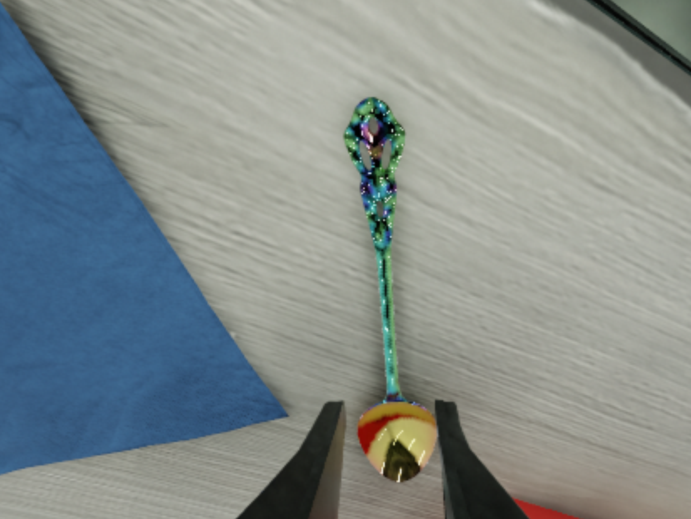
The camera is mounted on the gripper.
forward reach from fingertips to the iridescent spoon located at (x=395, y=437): 7.0 centimetres.
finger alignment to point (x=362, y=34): 0.9 centimetres to the left, 13.7 centimetres up.
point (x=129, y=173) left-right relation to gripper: Left.
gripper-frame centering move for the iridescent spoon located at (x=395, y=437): 0.1 centimetres to the left, 5.3 centimetres down.
